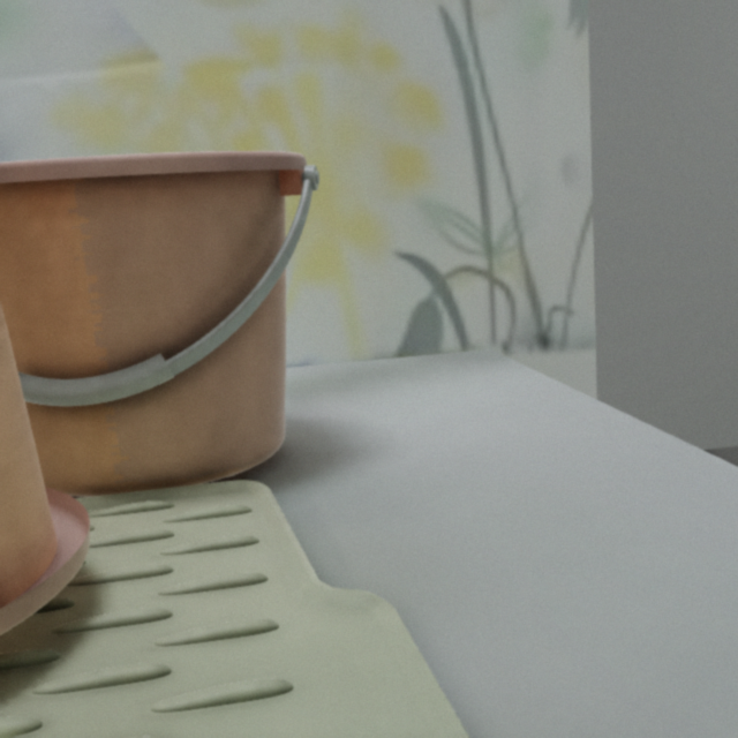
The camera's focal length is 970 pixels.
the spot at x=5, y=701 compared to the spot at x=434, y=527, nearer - The spot at x=5, y=701.
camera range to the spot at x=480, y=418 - 23 inches.
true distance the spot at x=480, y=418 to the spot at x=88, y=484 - 9 inches.
